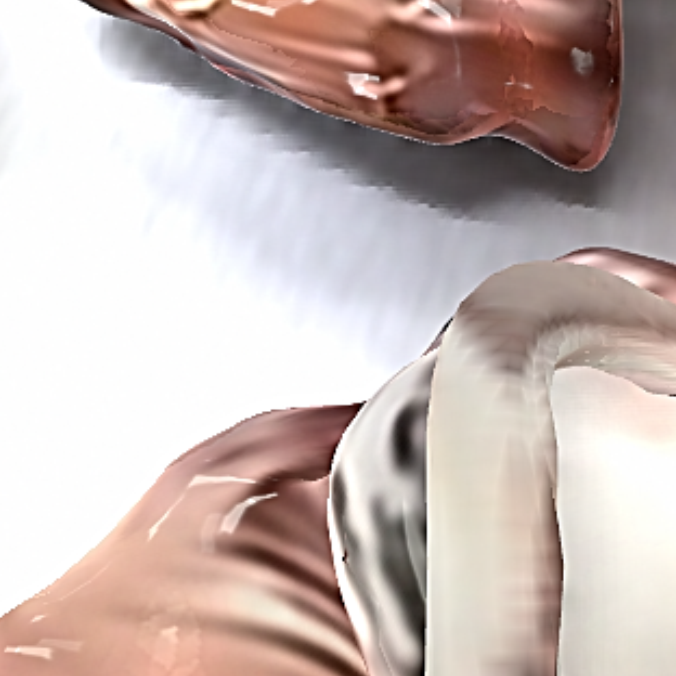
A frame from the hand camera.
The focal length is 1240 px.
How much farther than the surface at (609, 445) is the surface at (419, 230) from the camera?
19.2 cm.
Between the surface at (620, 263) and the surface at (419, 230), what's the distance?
14.1 cm.
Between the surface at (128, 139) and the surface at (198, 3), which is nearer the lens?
The surface at (198, 3).
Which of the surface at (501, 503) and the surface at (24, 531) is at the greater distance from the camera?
The surface at (24, 531).
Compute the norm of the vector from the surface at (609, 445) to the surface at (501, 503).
3.8 cm.
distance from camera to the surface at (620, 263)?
18.2 cm.
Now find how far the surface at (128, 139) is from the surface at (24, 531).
10.8 cm.
